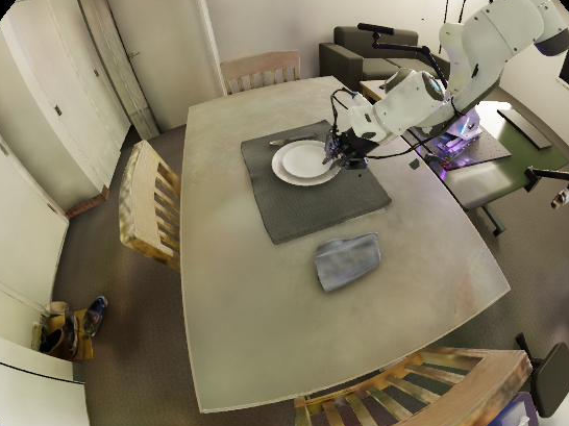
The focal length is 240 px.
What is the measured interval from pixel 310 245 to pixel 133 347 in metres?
1.30

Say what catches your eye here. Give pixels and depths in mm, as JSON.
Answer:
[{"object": "blue cloth napkin", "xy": [342, 270], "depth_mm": 452}, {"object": "large white plate", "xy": [281, 170], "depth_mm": 674}, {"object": "small white empty plate", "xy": [308, 154], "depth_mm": 701}, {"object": "chair", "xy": [133, 219], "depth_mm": 481}, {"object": "shoe", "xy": [69, 336], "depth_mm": 1032}]

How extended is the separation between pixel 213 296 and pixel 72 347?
158.2cm

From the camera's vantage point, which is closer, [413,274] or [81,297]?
[413,274]

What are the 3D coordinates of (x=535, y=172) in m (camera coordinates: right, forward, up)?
(0.994, 0.585, 0.179)

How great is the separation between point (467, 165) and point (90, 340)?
2219mm

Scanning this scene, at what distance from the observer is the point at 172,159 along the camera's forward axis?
6.847 feet

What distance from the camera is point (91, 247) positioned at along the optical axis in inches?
61.58

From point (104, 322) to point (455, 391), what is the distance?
5.865ft

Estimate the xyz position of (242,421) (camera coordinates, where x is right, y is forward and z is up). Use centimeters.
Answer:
(-20.5, 83.3, -97.9)

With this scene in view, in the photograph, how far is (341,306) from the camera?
0.44 meters

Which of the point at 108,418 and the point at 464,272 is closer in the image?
the point at 464,272

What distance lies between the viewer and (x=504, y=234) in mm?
1248

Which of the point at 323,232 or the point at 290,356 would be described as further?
the point at 323,232

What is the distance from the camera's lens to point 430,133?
466mm

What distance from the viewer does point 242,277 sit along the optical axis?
0.51m

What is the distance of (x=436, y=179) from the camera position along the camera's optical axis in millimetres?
622

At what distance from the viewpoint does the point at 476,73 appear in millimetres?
306
